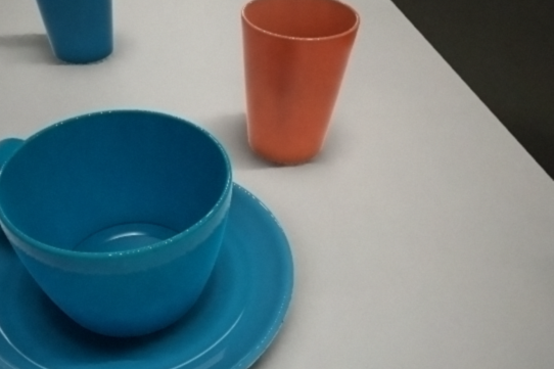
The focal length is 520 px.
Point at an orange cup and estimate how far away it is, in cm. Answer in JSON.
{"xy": [283, 33], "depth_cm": 20.3}
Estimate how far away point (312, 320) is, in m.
0.152
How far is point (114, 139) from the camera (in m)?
0.154
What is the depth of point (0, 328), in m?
0.142
